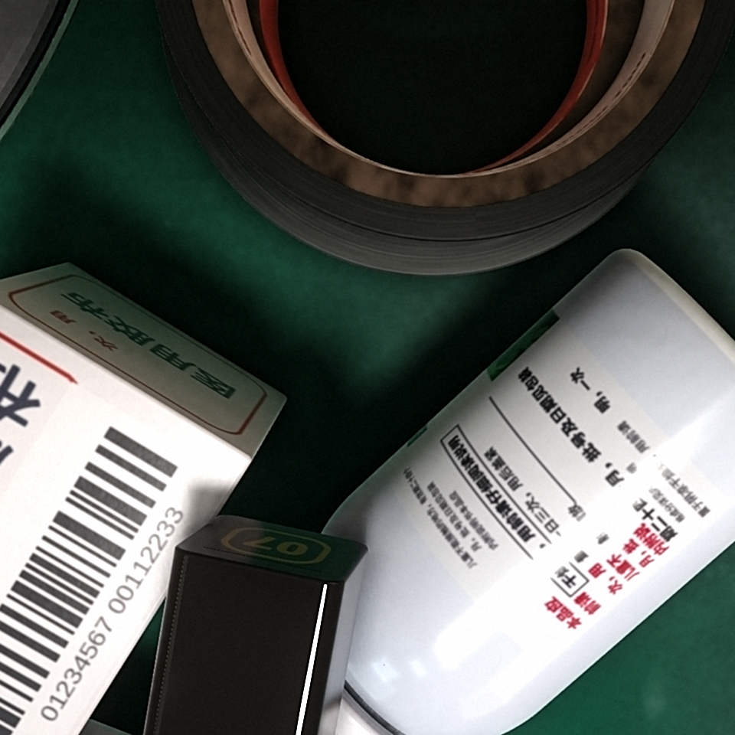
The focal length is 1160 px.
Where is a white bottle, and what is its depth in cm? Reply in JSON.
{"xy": [504, 590], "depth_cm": 12.4}
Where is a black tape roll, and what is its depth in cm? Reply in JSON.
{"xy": [227, 65], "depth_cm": 11.6}
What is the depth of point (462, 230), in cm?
11.9
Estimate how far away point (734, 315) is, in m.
0.156
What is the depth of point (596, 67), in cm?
13.4
